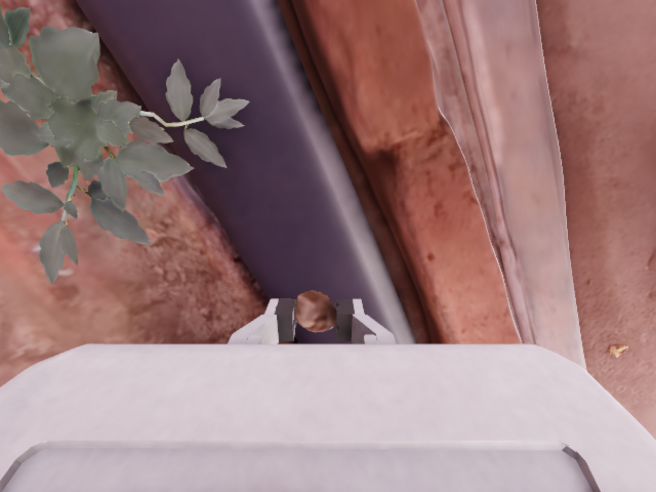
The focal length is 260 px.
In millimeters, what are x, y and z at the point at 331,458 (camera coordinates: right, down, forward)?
(1, 56, 69)

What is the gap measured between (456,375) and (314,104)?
0.179 metres

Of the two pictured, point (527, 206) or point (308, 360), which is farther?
point (527, 206)

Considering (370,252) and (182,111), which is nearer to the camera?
(182,111)

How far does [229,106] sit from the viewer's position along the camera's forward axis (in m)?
0.145

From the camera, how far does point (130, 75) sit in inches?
6.84

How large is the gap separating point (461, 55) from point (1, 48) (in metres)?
0.324

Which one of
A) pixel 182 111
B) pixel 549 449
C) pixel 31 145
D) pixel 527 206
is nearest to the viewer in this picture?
pixel 549 449

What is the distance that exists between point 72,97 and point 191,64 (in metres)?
0.098

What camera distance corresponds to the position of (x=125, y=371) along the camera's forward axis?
0.297 ft

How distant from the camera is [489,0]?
0.807 ft

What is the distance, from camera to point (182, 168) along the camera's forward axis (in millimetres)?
105

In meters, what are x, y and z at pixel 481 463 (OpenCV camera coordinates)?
(0.039, 0.056, 0.068)

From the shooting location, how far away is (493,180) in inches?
11.79

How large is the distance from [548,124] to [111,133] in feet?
1.228

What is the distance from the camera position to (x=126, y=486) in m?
0.063

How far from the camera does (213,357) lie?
0.096 meters
